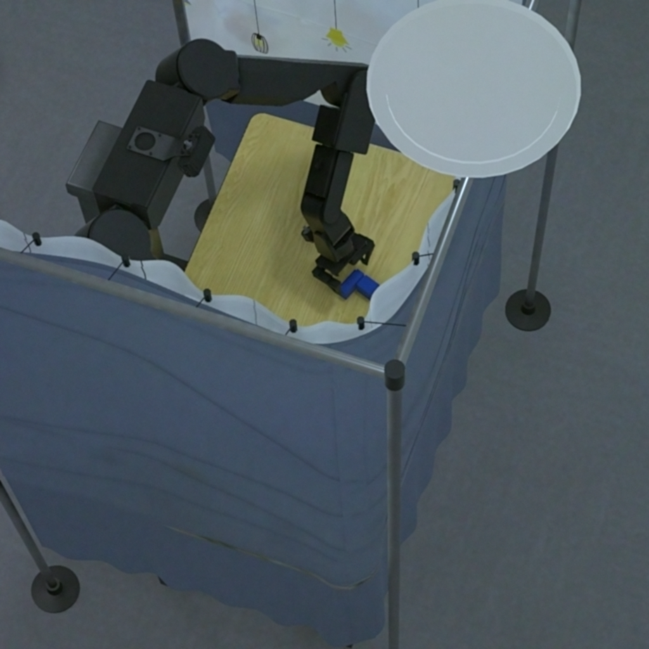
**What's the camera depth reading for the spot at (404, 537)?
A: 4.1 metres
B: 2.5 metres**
A

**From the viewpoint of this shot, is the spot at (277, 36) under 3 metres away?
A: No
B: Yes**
A

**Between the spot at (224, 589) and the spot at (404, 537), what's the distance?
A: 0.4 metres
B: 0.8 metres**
A

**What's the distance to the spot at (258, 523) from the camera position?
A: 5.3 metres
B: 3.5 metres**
B

